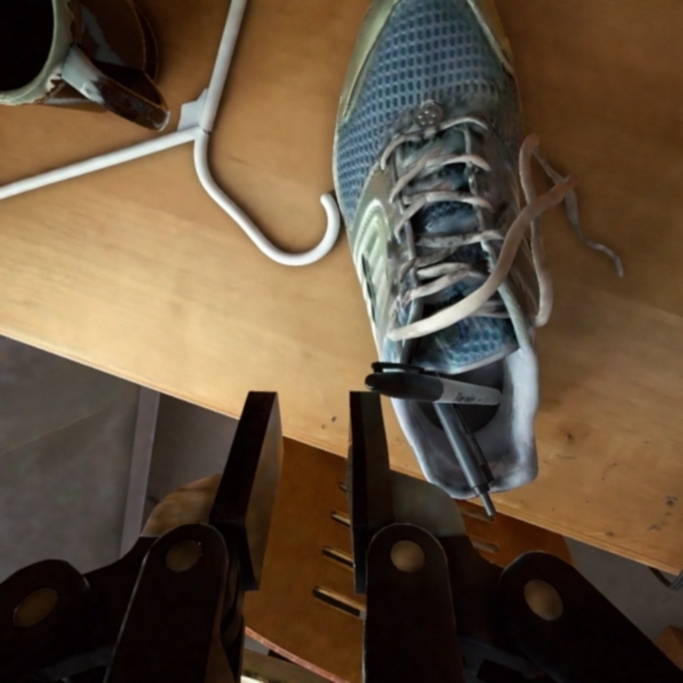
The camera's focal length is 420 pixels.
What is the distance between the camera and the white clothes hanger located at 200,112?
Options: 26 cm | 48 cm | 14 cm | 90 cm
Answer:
26 cm
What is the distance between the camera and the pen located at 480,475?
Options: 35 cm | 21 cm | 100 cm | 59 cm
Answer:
21 cm
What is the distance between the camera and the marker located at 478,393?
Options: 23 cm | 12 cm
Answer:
23 cm
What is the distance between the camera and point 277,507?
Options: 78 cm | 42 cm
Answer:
42 cm
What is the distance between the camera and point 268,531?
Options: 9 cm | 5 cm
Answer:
9 cm
